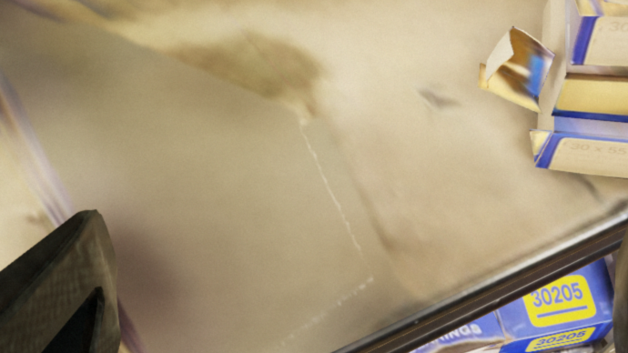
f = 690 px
Depth-wise, the roller bearing box located at (612, 93) or the surface at (593, 272): which comes first?
Answer:
The roller bearing box located at (612, 93).
What's the extra depth of the surface at (610, 1) beyond the surface at (23, 302)?
Answer:
7.9 centimeters.
Camera distance of the surface at (76, 216)?
Answer:
11.0 centimeters.
If I drew a straight line from the surface at (43, 253) to the roller bearing box located at (612, 93), how long would it be?
Answer:
15.4 centimeters.
